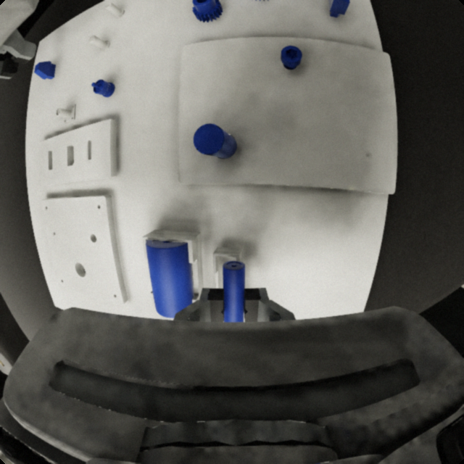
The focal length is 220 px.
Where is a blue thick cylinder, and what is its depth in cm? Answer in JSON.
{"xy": [175, 282], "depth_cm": 15.1}
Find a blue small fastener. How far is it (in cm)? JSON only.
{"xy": [291, 53], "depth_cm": 10.2}
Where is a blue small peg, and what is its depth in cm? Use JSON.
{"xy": [48, 72], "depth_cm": 14.1}
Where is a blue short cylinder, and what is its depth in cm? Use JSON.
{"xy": [204, 141], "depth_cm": 10.2}
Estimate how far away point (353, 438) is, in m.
0.035
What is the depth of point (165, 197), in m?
0.167
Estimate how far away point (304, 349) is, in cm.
7.7
